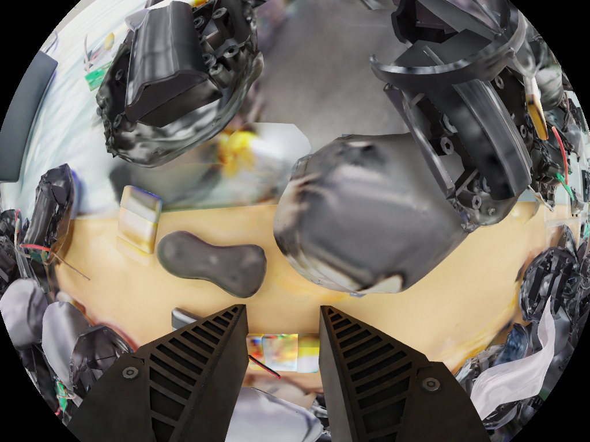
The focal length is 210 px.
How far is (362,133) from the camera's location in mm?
62

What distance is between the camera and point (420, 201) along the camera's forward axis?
0.049m

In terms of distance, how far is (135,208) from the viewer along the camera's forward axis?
0.243 ft

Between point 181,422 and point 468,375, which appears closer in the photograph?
point 181,422

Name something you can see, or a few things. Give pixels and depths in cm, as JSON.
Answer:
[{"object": "battery", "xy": [129, 242], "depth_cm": 7.5}]

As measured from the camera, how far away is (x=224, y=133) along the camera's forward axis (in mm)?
75

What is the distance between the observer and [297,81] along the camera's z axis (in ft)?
0.209

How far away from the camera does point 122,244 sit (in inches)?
2.95

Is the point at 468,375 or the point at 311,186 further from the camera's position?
the point at 468,375

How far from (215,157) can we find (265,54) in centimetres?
4.2

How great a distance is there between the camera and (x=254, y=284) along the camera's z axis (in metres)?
0.074

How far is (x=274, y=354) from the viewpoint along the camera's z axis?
0.250 ft

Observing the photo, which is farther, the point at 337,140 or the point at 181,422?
the point at 337,140

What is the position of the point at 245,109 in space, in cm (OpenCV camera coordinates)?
(-1.9, -4.3, 7.2)

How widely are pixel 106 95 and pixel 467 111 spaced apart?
10.0 cm

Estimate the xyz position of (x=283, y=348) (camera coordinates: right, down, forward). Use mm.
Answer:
(-5, 52, 76)

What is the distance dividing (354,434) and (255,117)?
9.8 centimetres

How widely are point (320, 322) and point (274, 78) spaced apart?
93 mm
